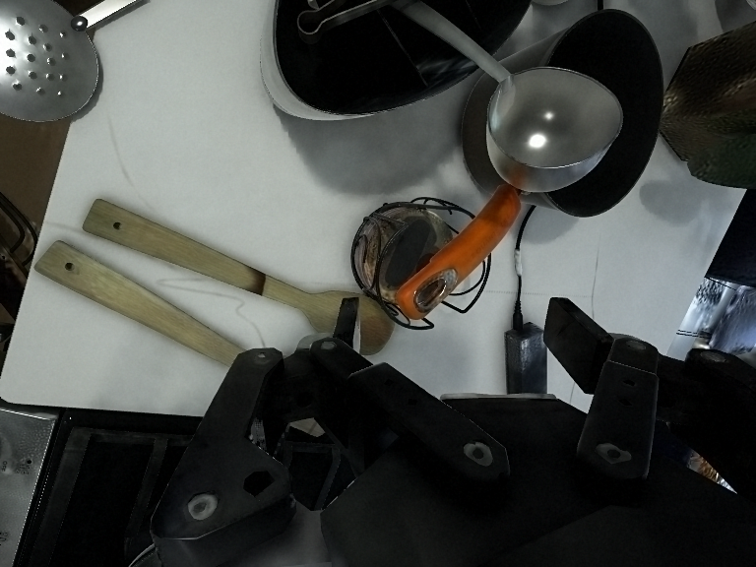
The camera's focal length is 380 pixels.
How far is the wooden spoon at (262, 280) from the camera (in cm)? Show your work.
Actual size ~ 29.6 cm
Endpoints: (92, 204), (390, 337)
Apparent size = sqrt((390 - 92)**2 + (337 - 204)**2) = 326 px
Depth = focal length * actual size / apparent size = 380 * 29.6 / 326 = 34.5 cm
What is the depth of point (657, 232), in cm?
60.8
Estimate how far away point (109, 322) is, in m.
0.321
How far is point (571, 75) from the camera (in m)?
0.206
